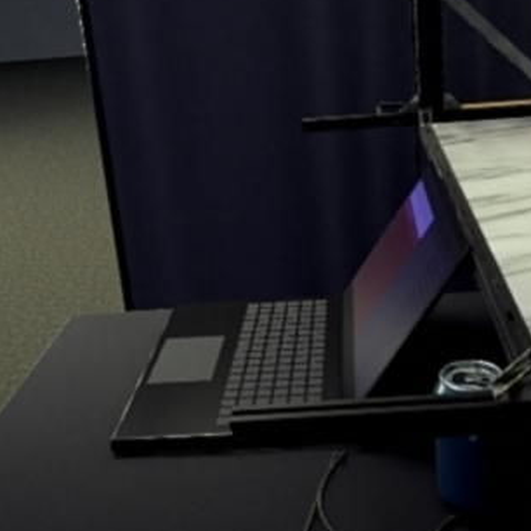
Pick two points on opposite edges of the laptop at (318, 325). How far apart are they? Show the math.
True size ≈ 42.7 cm
Endpoints: (111, 444), (469, 239)
Size in the image = √((469 - 111)² + (444 - 239)²) = 413 px
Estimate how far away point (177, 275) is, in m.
2.24
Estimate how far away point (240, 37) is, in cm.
202.5
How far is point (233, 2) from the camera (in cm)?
200.4
